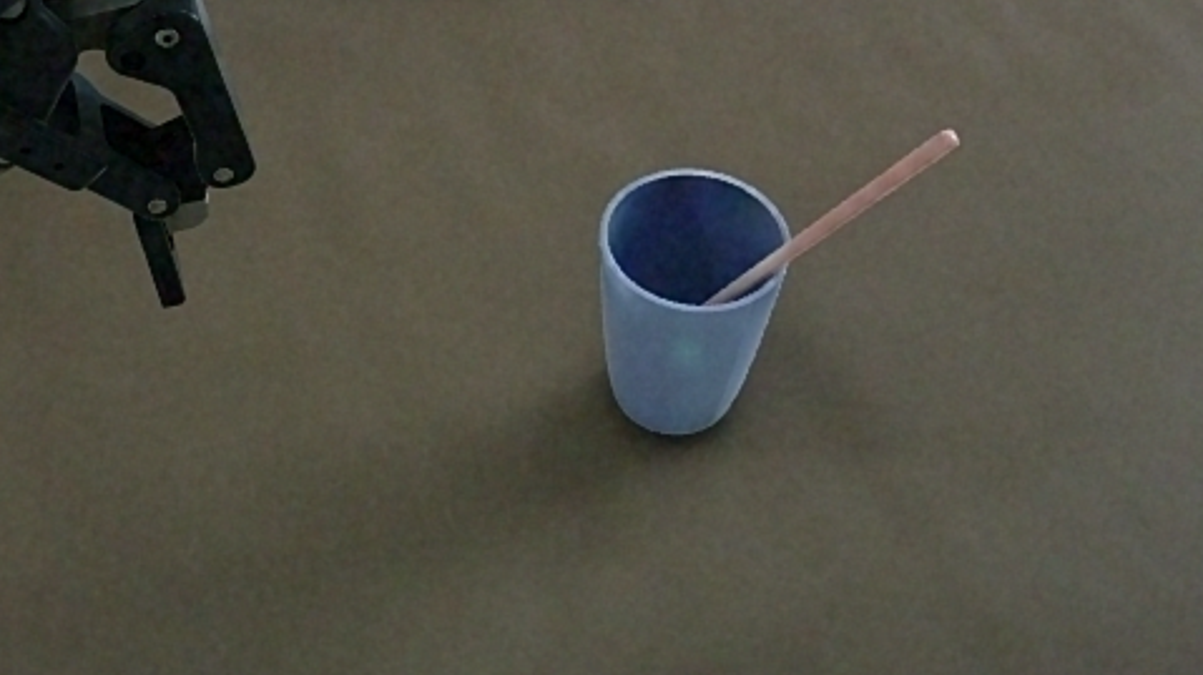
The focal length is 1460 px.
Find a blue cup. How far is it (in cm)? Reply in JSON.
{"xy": [691, 259], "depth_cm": 66.1}
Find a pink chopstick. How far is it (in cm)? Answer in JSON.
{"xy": [832, 219], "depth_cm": 55.6}
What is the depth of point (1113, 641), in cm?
60.7
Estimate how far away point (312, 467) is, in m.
0.645
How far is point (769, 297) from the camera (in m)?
0.592
